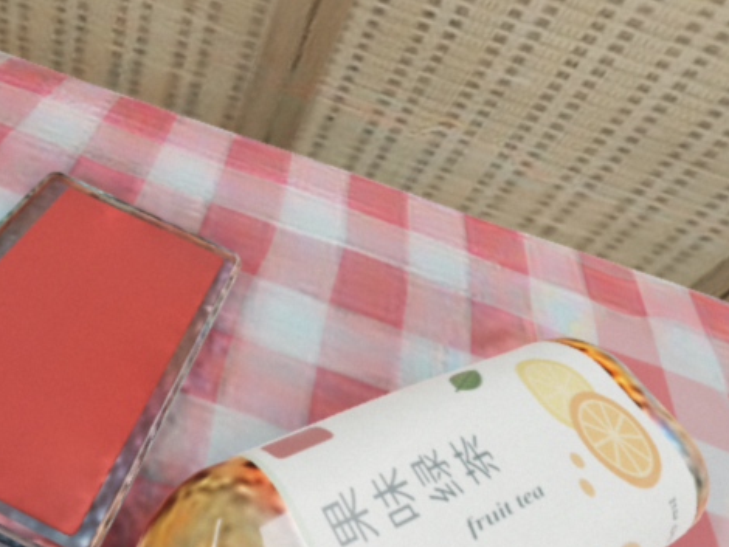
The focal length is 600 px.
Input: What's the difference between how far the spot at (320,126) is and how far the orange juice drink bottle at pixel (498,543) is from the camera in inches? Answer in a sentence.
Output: That's about 18.0 in.
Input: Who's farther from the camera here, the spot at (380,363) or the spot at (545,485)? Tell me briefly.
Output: The spot at (380,363).
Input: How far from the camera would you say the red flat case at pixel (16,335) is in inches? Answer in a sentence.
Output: It's about 6.6 in away.
